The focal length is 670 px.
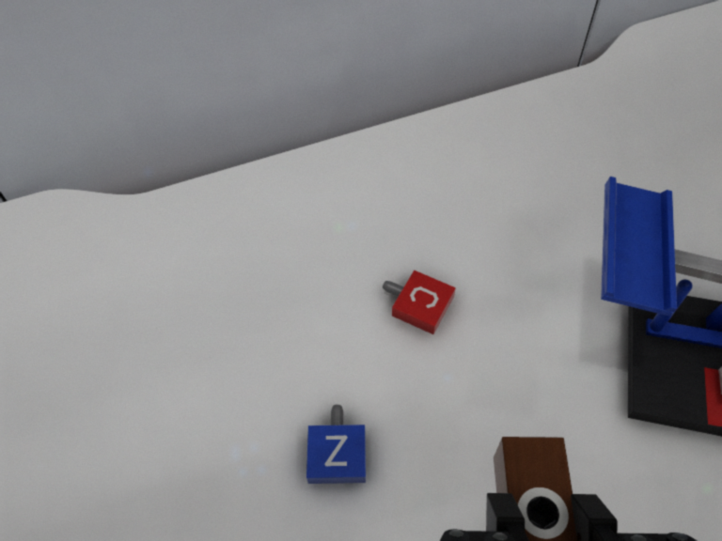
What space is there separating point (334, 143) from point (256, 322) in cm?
13.3

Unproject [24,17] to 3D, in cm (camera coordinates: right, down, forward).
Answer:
(-16.3, -12.3, 32.7)

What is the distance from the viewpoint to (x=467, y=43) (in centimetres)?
44.1

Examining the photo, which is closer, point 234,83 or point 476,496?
point 476,496

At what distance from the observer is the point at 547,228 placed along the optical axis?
380 millimetres

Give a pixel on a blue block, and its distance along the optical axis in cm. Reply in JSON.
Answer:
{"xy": [343, 448], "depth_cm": 30.2}

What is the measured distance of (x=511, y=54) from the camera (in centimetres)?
46.4

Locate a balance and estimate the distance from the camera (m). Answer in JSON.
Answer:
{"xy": [693, 352], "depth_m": 0.326}

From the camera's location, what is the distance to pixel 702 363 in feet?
1.06

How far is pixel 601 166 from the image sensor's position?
15.97 inches

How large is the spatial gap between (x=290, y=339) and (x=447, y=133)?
0.558ft

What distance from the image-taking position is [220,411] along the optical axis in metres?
0.32

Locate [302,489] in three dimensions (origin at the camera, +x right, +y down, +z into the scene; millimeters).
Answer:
(-26, 98, 301)

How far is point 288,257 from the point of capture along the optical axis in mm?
372

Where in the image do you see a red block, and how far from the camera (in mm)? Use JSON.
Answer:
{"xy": [423, 289], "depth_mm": 348}

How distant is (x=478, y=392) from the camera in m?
0.33

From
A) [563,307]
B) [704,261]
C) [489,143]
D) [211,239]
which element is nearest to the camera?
[704,261]

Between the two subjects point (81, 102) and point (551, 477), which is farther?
point (81, 102)

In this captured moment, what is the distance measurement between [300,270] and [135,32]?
0.496 feet

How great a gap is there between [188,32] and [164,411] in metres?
0.20
